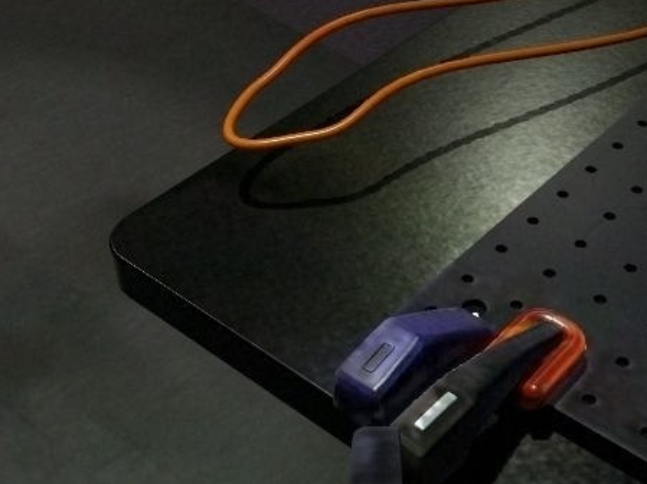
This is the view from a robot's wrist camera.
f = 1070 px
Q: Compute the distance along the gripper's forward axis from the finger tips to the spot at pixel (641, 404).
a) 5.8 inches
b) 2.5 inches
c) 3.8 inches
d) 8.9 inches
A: d
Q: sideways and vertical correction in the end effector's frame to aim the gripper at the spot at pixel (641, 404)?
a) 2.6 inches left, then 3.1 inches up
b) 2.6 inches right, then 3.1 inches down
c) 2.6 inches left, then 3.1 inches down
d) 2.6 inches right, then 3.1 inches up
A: b
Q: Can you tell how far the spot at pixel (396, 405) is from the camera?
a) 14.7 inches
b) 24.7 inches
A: a
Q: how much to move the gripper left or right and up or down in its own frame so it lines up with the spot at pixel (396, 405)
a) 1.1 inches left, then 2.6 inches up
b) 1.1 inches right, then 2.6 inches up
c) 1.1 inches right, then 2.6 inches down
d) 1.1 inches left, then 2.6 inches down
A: d
